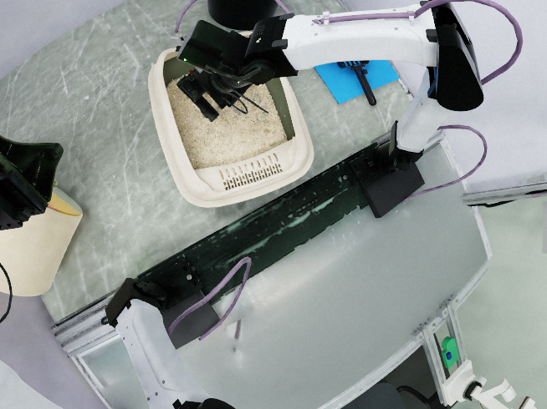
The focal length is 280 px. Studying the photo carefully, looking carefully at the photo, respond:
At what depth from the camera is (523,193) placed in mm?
508

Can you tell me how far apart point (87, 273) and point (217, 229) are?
1.015 feet

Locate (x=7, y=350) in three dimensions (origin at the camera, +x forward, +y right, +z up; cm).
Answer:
(28.1, -48.8, -26.9)

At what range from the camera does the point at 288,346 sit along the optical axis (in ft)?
1.864

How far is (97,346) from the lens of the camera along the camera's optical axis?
468mm

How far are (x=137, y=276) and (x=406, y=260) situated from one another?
647 mm

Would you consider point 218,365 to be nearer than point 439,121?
No

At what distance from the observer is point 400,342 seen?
64.1cm

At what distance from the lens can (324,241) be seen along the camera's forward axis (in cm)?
60.5

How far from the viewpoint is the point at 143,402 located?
47.7cm

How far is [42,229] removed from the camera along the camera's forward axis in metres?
0.317

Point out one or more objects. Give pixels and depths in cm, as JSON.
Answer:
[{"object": "black slotted litter scoop", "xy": [361, 78], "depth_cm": 65.1}]

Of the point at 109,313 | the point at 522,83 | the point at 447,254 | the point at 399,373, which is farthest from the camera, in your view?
the point at 399,373

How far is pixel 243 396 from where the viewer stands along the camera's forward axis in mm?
535

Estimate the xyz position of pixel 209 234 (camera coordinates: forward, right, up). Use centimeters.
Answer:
(55.1, -13.1, -6.2)

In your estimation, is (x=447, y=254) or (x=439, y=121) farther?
(x=447, y=254)

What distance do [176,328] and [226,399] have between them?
225 millimetres

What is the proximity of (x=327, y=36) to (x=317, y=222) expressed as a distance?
0.409 metres
